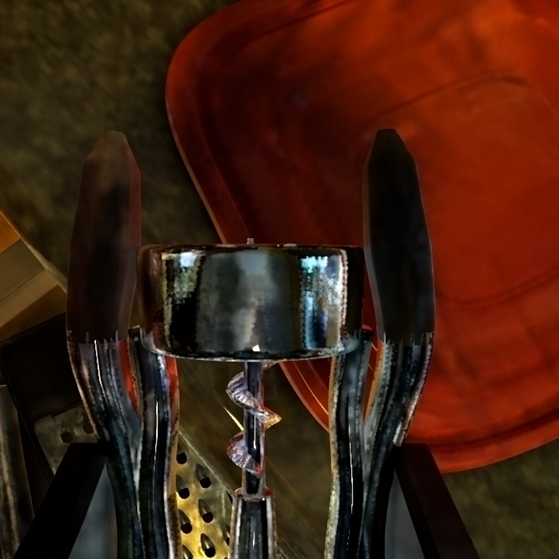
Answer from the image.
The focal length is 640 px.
(1) Where's the point at (557, 160) relative to the claw, left or right?
(A) right
(B) left
Solution: (A) right
(2) From the camera's perspective on the wrist, up or down to point at the point at (557, 160)?
(A) up
(B) down
Solution: (A) up
(3) Along the approach direction, how far must the gripper still advance to reach the point at (550, 293)?
(A) 9 centimetres
(B) 4 centimetres
Solution: (A) 9 centimetres
(4) Lateral shift needed to align the end effector with the point at (557, 418)?
(A) left: 9 centimetres
(B) right: 9 centimetres
Solution: (B) right: 9 centimetres
